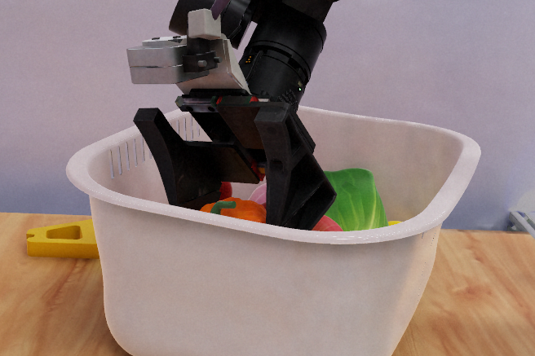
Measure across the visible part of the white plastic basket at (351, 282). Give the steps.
True size ≈ 26.9 cm
Edges: (92, 220), (431, 270)
Apparent size = sqrt((431 - 92)^2 + (270 - 220)^2) = 343 px
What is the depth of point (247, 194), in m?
0.842
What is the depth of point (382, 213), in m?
0.740
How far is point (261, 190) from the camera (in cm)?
79.2
